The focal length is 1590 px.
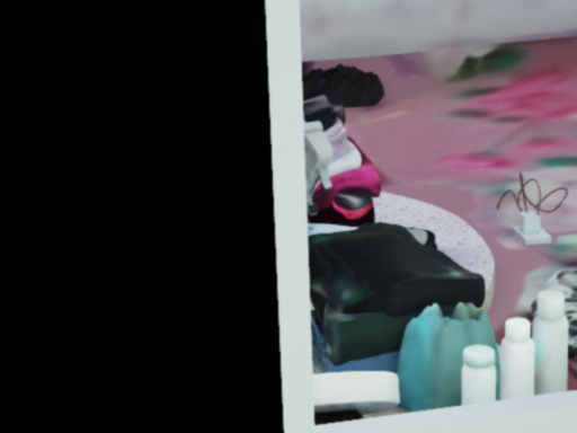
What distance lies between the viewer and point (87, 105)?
215.8 centimetres

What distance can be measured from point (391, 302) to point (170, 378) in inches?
29.97

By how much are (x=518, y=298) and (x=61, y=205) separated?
5.711ft

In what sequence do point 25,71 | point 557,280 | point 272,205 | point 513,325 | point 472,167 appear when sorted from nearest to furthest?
point 25,71 → point 272,205 → point 513,325 → point 557,280 → point 472,167

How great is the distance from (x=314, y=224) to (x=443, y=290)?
2.659ft

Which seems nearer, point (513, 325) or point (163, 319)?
point (163, 319)

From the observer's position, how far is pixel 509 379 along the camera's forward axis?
108.94 inches

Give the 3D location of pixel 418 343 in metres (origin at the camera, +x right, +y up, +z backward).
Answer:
(0.239, -0.233, -2.924)

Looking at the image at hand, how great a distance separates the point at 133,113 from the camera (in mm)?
2176

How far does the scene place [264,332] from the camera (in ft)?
7.619

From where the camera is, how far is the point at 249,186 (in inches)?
88.42

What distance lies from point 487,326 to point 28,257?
3.366 feet

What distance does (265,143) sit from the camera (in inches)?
87.83

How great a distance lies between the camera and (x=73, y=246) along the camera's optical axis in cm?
221.7

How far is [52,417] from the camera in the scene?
2292mm

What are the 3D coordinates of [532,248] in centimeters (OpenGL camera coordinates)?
(61.4, -8.1, -401.1)

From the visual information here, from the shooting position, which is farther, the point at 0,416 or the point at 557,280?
the point at 557,280
